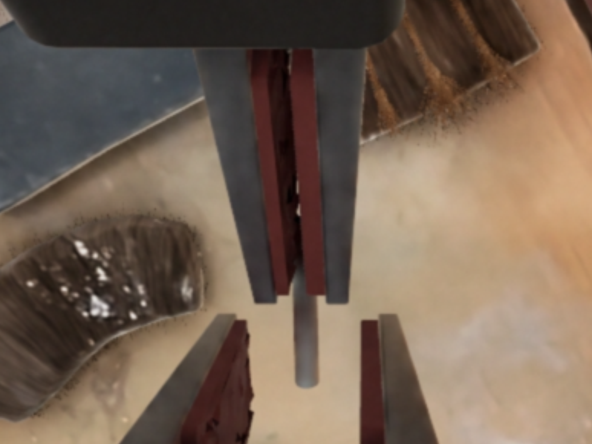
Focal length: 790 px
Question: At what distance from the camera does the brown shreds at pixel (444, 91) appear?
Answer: About 21.3 centimeters

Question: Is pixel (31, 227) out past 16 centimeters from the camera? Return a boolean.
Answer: True

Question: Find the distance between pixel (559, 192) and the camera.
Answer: About 22.8 centimeters

